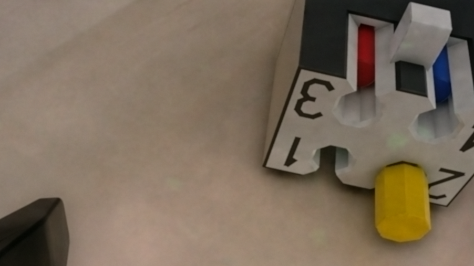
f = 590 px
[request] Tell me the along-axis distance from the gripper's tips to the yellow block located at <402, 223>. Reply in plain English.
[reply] The yellow block located at <402, 223> lies ahead of the gripper tips, along the gripper axis, by 3.5 cm.
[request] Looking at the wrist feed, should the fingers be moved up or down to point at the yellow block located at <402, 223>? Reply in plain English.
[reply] In this camera frame, the fingers aim at the yellow block located at <402, 223> once they move down.
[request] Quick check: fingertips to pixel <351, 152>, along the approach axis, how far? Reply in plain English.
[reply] To be level with pixel <351, 152>, the gripper must still advance 5.0 cm.
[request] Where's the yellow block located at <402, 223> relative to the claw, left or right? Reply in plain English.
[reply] The lateral correction needed for the yellow block located at <402, 223> is to the right.
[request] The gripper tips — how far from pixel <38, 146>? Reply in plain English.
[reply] Straight-line range from the fingertips to pixel <38, 146>: 8.4 cm.
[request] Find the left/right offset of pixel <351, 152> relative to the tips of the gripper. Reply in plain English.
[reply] I need to move sideways to line up with pixel <351, 152>, and the move is 2.6 cm to the right.
